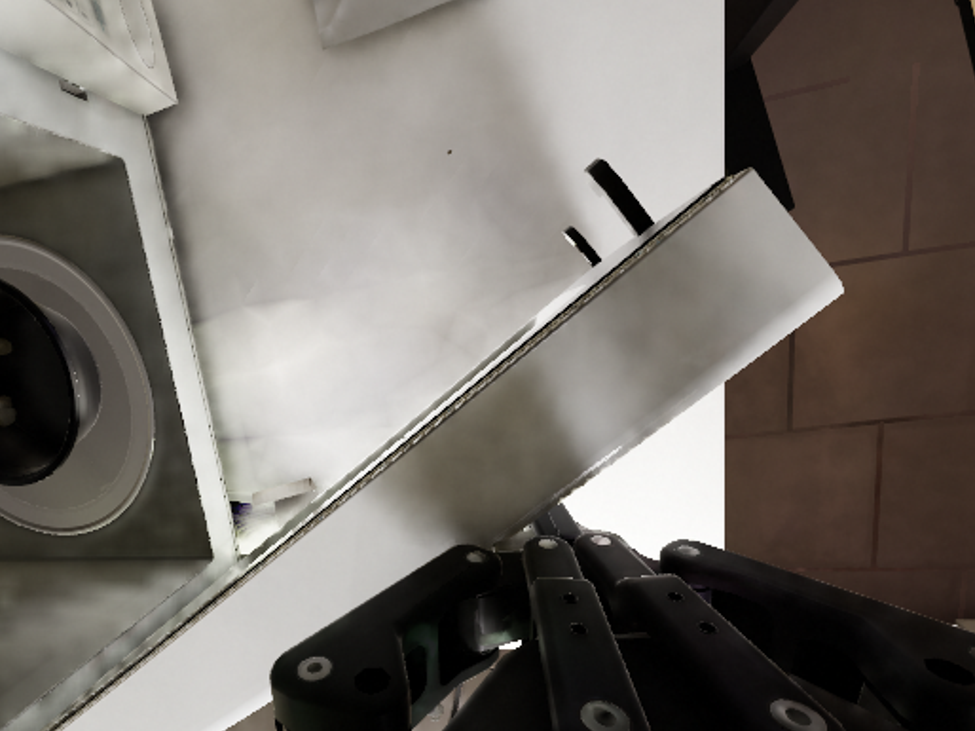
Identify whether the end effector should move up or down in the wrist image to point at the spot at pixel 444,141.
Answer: Up.
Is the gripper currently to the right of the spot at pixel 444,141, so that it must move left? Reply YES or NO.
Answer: YES.
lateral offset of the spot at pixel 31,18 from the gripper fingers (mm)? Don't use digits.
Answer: Two hundred seventy-five millimetres to the left.
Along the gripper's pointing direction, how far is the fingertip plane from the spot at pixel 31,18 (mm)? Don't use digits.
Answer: Two hundred eight millimetres.
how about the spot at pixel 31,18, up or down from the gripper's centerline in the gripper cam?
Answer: Up.
